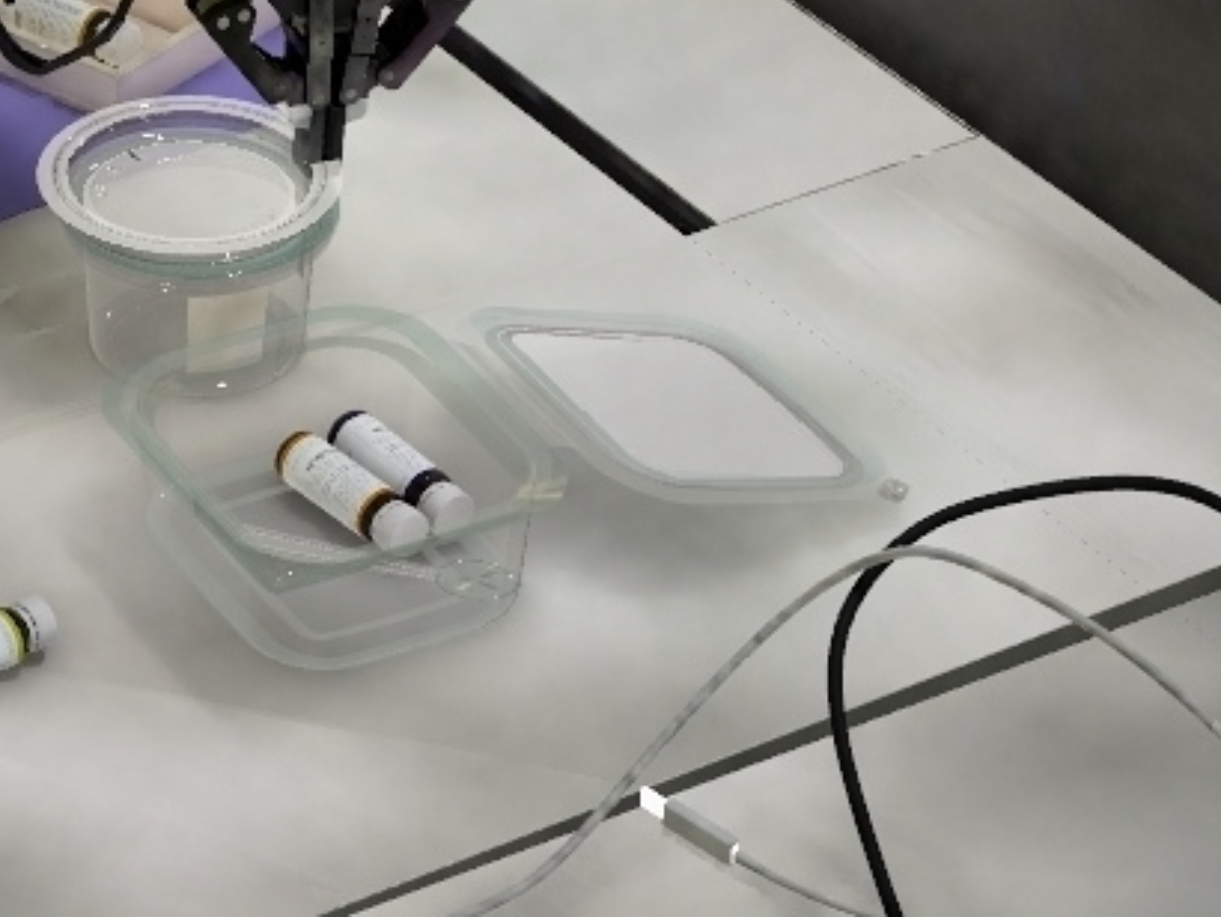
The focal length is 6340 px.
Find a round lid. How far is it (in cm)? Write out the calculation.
Location: (209, 186)
Endpoints: (36, 180), (341, 180)
Apparent span = 341 - 36 = 305 px
Actual span ≈ 13.4 cm
Depth = focal length × actual span / apparent span = 6340 × 13.4 / 305 = 278.5 cm
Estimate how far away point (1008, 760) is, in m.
2.58
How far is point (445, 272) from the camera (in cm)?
288.3
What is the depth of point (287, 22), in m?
2.75
